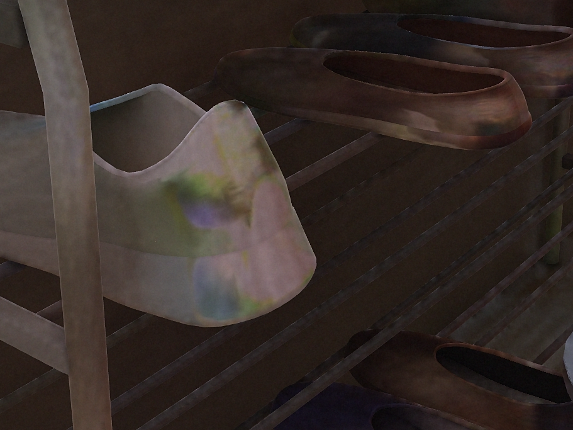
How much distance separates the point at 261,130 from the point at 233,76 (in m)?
0.183

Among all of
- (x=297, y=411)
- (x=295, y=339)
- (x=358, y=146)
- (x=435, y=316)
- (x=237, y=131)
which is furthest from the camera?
(x=435, y=316)

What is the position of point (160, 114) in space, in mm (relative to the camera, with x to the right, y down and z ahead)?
(-67, -54, 640)

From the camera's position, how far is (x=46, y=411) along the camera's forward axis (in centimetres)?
91.2

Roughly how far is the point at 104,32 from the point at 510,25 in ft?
0.959

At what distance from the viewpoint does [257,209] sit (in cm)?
55.4

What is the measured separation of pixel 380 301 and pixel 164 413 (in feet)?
1.681

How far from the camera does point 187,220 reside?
55.3 cm

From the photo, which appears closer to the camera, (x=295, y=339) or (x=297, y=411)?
(x=297, y=411)

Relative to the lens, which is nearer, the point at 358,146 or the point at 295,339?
the point at 358,146

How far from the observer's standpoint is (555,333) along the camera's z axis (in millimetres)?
1398

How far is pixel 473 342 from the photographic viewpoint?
1389 mm

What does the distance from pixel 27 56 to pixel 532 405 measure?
1.586 feet

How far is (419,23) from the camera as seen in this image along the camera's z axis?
92.5cm

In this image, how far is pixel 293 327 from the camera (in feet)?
2.876

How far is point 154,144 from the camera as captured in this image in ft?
2.164

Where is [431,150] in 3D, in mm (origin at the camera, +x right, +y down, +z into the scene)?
(153, -68, 1262)
